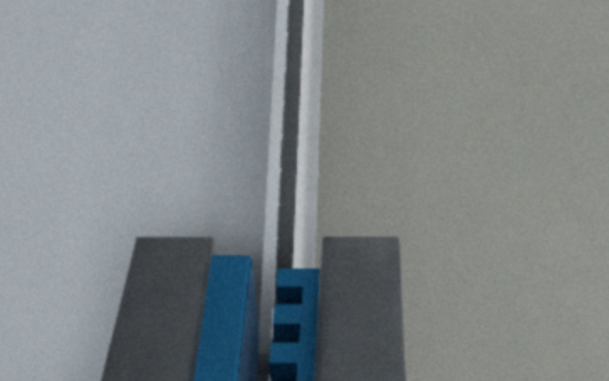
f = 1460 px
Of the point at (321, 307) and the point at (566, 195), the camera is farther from the point at (566, 195).
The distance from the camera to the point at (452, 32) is 23.1 cm.
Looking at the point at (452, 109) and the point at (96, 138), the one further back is the point at (452, 109).
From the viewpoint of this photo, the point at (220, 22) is 15.4 cm away.
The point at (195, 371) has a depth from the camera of 10.1 cm.
